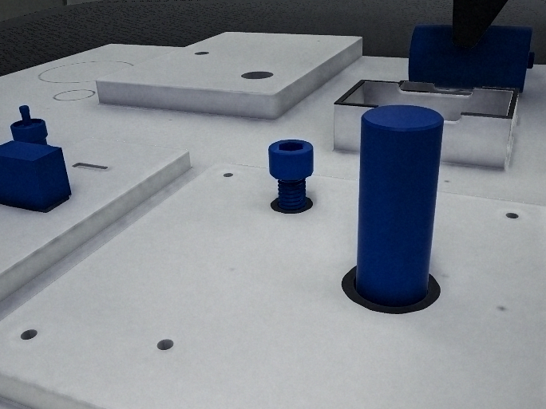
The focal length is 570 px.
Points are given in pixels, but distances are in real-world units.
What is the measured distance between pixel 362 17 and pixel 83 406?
55.5 cm

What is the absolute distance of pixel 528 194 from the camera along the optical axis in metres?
0.192

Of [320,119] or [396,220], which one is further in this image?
[320,119]

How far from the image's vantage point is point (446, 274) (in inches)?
5.33

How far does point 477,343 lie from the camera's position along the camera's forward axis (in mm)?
113

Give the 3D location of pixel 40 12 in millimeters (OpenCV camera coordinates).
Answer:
(-289, -239, 711)

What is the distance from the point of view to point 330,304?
0.416 ft

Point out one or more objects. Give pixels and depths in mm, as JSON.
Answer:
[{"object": "blue peg", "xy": [389, 196], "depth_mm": 114}, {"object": "small blue fastener", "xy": [288, 163], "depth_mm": 160}]

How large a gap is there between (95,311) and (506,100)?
184 mm

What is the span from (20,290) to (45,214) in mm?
30

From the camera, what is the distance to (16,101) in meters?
0.325

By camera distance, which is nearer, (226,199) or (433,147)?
(433,147)

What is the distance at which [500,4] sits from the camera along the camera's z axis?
25.9 cm

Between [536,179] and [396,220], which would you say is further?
[536,179]

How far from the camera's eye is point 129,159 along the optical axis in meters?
0.211

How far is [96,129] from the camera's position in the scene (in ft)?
0.897

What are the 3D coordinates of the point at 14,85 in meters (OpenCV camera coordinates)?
(-0.162, -0.075, 0.359)

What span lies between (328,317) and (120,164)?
0.115 meters
